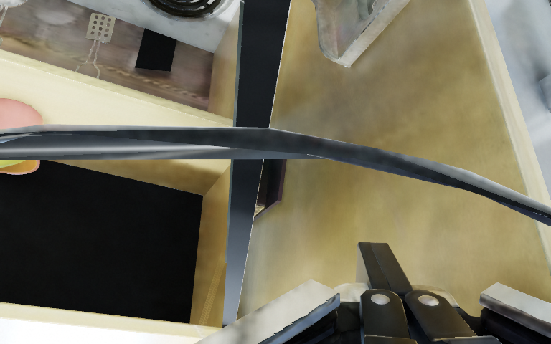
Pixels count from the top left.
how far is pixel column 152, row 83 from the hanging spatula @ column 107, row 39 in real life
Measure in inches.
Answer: About 3.5 inches apart.
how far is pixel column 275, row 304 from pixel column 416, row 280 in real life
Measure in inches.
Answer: About 3.6 inches apart.
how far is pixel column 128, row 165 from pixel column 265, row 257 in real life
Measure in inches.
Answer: About 8.0 inches apart.
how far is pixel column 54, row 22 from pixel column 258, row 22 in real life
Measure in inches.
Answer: About 21.9 inches apart.
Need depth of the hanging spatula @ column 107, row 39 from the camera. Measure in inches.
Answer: Looks like 19.8 inches.
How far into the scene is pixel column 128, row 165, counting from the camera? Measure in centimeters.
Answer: Close to 45.2 centimeters.
